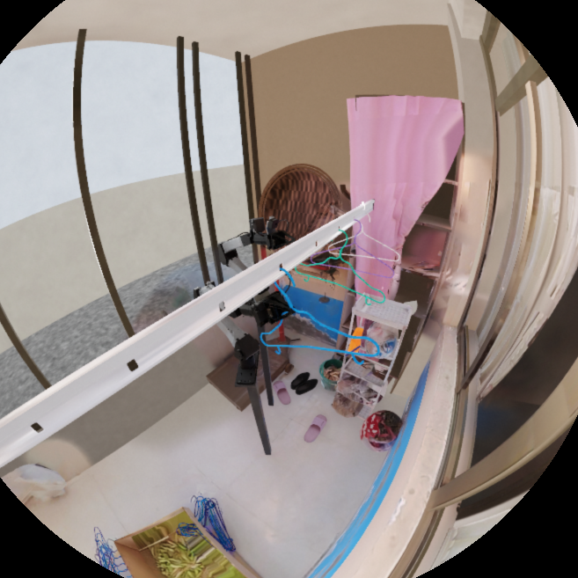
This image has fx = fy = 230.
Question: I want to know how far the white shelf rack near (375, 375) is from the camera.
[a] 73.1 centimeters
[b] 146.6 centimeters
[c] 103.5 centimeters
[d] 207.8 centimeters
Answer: b

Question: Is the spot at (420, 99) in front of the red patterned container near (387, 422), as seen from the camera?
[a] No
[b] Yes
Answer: b

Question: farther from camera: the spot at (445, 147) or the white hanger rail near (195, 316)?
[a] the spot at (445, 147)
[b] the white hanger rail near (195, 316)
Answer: a

